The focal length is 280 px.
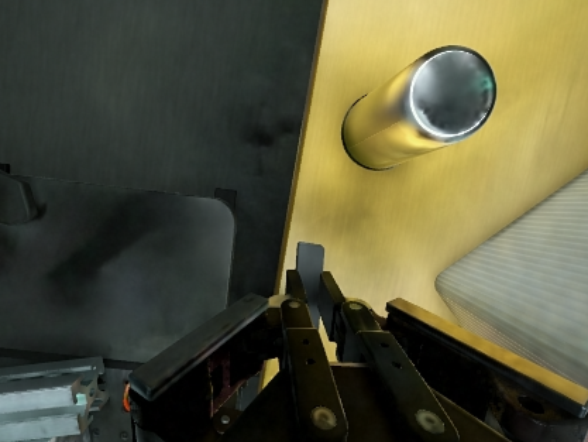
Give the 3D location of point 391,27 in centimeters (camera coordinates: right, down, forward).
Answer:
(7.5, -15.8, 24.2)

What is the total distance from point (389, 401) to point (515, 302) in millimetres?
155

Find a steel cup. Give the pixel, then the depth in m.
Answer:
(413, 96), 0.156 m

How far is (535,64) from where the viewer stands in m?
0.261

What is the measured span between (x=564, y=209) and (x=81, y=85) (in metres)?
1.195

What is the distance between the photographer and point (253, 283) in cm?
99.2

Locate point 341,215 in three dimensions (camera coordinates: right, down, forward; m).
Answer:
(0.037, -0.004, 0.252)

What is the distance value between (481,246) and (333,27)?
223 mm

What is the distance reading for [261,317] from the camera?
4.42 inches

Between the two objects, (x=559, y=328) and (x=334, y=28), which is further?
(x=334, y=28)

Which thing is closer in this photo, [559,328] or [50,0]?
[559,328]

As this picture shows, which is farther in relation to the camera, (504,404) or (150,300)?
(150,300)

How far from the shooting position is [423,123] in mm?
158

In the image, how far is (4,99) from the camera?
0.822 meters

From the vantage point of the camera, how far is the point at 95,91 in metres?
0.860

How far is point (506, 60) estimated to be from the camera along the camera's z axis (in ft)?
0.845

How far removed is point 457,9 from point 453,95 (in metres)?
0.147

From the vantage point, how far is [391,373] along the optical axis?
85 millimetres
